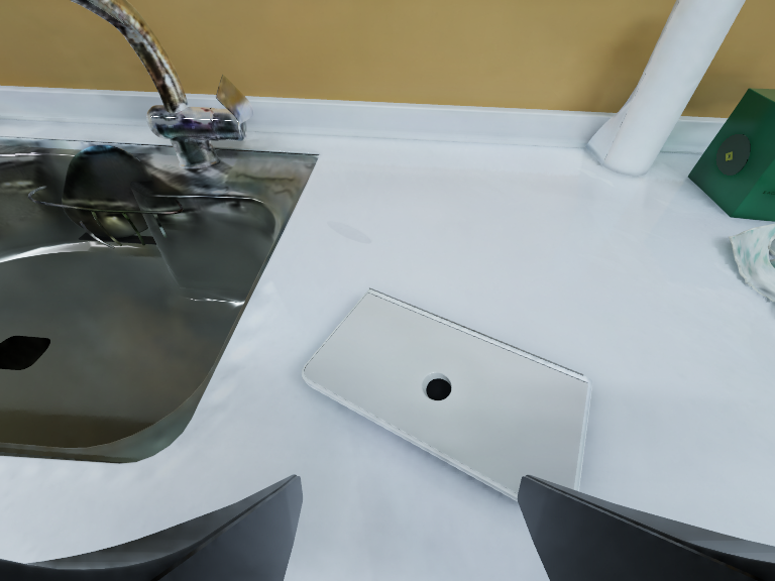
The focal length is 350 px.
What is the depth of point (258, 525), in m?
0.077
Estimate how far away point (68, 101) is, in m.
0.592
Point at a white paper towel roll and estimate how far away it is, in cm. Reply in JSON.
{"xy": [689, 37], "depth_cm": 39.7}
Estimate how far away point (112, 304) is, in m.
0.593
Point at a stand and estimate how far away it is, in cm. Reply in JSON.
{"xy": [397, 383], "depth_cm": 23.1}
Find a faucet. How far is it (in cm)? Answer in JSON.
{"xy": [213, 122], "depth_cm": 48.6}
